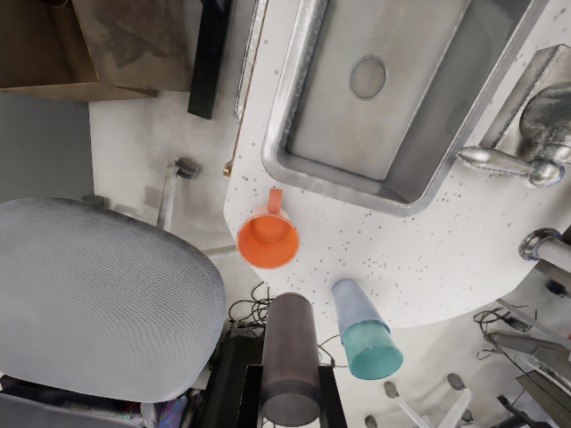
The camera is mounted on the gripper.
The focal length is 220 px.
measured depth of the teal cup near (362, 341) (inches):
7.3
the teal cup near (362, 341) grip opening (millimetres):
43
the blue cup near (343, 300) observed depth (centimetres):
23.5
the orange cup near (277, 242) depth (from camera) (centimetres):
23.5
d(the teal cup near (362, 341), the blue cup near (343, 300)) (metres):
0.051
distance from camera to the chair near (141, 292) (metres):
0.374
